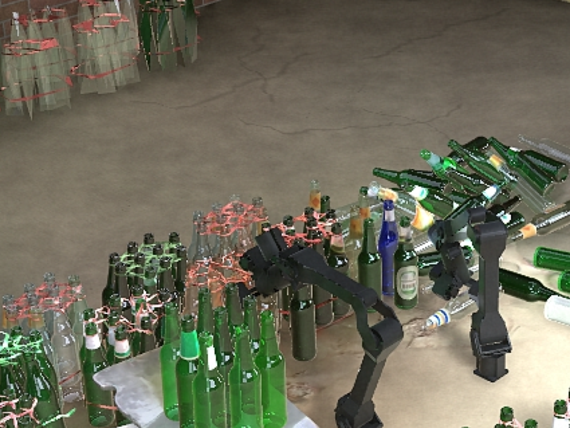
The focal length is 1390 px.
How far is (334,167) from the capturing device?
4537 mm

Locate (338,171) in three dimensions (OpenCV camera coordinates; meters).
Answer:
(0.174, -0.139, 4.507)

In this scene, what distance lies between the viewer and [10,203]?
4408 millimetres

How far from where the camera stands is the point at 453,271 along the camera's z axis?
11.641 ft

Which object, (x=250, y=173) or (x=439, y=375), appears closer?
(x=439, y=375)

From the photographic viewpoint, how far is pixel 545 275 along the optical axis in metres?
3.828

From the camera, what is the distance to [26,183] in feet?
14.885

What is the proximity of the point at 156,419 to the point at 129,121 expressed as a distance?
219.4 cm

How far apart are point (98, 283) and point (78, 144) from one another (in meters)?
1.005

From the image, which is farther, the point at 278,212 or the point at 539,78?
the point at 539,78

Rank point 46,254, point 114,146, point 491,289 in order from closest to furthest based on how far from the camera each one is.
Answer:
point 491,289 → point 46,254 → point 114,146

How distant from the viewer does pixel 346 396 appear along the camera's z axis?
3.072 meters

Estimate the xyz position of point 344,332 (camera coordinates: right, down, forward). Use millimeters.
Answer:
(153, 307, 3617)

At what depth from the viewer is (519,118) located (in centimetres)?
482.5

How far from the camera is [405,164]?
4529 millimetres

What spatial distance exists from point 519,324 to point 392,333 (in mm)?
810

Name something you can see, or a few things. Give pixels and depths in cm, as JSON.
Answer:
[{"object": "grey stone slab", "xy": [124, 377], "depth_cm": 306.7}, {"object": "green bottle", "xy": [553, 256], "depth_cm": 381.4}]

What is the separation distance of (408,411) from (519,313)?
1.759ft
